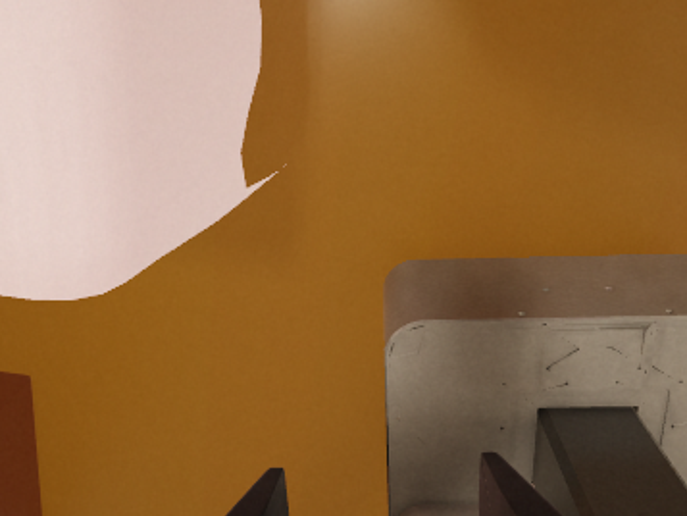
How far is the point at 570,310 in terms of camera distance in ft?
2.15

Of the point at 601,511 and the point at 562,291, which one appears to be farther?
the point at 562,291

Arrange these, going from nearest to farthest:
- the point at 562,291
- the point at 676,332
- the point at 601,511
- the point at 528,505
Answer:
the point at 528,505 < the point at 601,511 < the point at 676,332 < the point at 562,291

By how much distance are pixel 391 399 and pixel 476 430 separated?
11.6 centimetres

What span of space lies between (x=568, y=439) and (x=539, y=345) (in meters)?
0.11

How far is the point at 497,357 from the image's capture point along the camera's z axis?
66.4 centimetres

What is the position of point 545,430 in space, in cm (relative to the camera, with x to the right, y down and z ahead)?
(24.2, 20.5, 66.5)

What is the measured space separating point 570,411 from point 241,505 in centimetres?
67.5

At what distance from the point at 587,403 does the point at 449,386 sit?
6.82 inches

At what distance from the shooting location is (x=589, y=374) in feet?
2.18

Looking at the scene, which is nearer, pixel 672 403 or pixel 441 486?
pixel 672 403

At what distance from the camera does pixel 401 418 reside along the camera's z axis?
2.316 feet

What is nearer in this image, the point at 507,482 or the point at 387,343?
the point at 507,482

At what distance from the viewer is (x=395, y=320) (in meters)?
0.69

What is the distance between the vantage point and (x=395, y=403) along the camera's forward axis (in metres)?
0.70

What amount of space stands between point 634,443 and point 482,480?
623 millimetres

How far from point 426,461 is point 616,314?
30.1 cm

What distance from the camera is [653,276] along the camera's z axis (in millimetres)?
730

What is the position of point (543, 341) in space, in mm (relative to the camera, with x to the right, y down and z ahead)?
(237, 99, 654)

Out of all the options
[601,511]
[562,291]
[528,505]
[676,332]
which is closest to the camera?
[528,505]

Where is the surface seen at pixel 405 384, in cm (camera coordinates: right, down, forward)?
(7.6, 15.4, 68.5)

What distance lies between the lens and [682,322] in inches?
24.98

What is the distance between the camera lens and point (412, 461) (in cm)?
73.0
